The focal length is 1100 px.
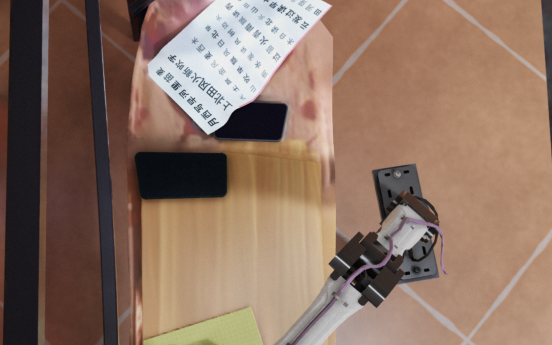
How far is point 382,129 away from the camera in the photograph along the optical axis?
8.274 ft

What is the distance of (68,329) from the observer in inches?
93.18

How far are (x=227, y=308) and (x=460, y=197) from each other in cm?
78.4

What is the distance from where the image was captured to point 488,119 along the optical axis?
2546 mm

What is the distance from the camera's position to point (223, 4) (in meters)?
2.072

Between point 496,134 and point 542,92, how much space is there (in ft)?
0.503

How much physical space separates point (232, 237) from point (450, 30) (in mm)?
920

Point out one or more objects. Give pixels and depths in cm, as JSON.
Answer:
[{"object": "printed paper sheet", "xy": [228, 49], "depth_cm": 204.7}, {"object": "black phone", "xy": [165, 183], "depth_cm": 195.5}]

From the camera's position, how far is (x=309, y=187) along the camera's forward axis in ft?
6.507

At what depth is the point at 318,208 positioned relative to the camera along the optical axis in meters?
1.975

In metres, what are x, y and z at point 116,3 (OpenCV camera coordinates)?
(-0.368, -0.390, 2.553)

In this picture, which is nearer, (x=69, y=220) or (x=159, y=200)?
(x=159, y=200)

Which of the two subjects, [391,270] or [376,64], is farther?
[376,64]

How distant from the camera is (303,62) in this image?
2060mm

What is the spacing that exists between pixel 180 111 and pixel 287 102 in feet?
0.649

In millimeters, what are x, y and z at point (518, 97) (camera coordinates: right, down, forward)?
(562, -173, 2564)

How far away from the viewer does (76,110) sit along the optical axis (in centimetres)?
248.6

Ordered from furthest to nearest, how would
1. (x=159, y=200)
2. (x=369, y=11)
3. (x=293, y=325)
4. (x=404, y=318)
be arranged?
(x=369, y=11) → (x=404, y=318) → (x=159, y=200) → (x=293, y=325)
